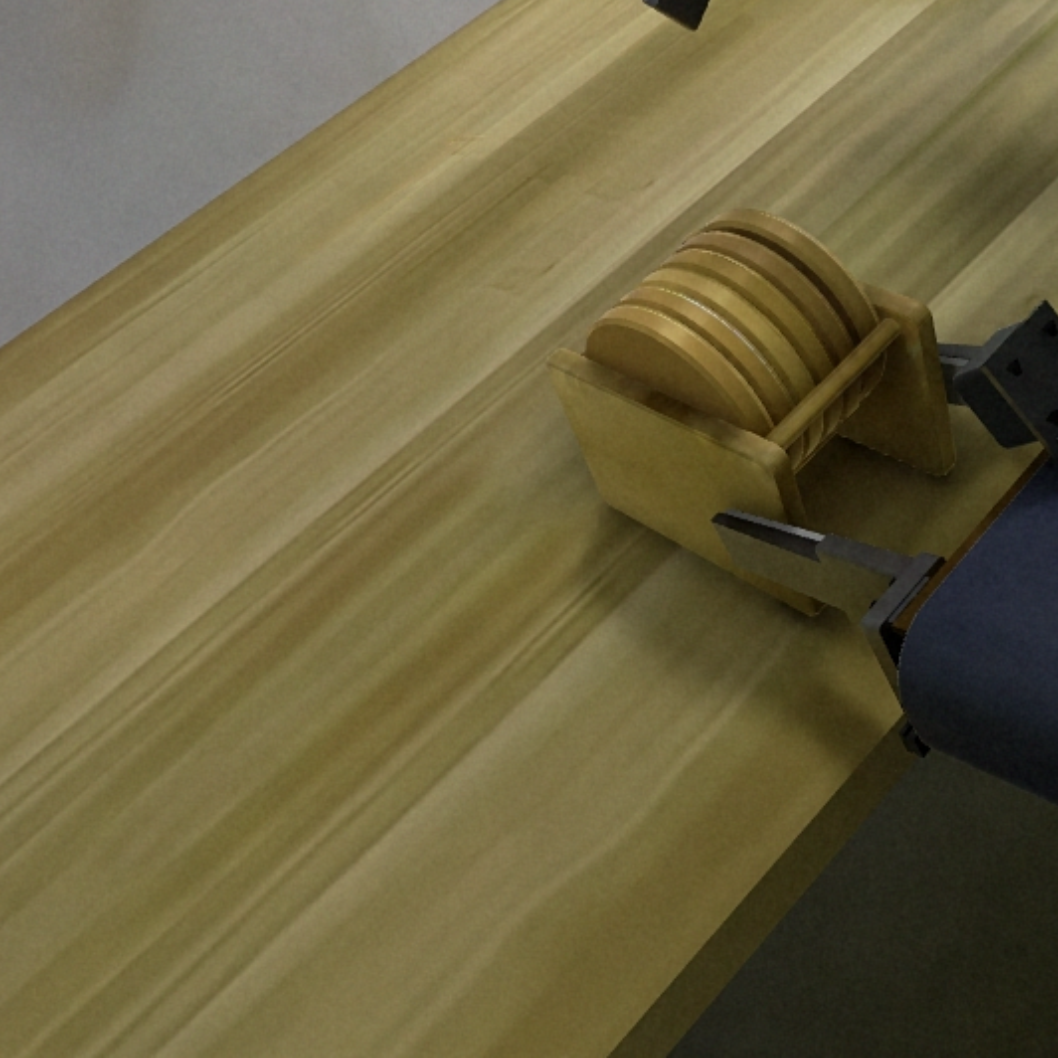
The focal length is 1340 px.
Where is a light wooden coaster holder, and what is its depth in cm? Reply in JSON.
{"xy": [655, 472], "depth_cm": 43.5}
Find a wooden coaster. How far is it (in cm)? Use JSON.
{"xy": [677, 281], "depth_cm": 40.4}
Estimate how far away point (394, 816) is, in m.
0.416
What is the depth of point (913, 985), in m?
1.065
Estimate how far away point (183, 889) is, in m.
0.419
